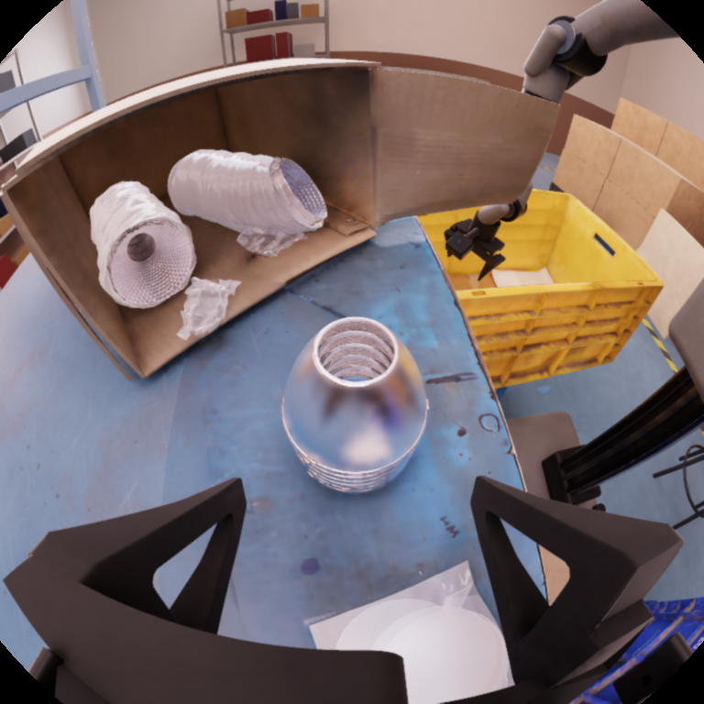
lateral gap from the gripper to the stacked reflector at x=351, y=427: left 0.3 centimetres
gripper lateral delta to the surface at x=31, y=427: left 29.3 centimetres
remaining stroke from fingertips to the stacked reflector at x=351, y=427: 1.0 centimetres
fingertip proximity the surface at x=350, y=163 or the surface at x=264, y=266: the surface at x=264, y=266
TCP to the surface at x=31, y=427 along tool axis: 5.9 centimetres
